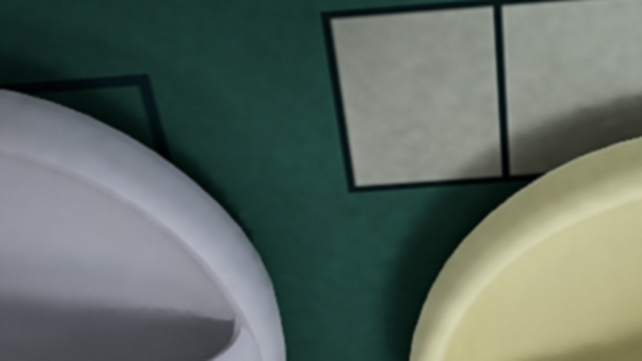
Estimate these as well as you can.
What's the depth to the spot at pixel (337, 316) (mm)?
272 mm

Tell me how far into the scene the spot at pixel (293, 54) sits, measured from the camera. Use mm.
228 mm

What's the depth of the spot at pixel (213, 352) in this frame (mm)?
255 mm

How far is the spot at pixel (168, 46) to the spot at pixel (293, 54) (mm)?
23 mm

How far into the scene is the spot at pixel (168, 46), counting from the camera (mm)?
229 mm

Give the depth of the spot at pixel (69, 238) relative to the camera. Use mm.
237 mm

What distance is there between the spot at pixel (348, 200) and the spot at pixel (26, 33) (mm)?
70 mm

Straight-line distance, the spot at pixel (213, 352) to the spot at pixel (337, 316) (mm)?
31 mm

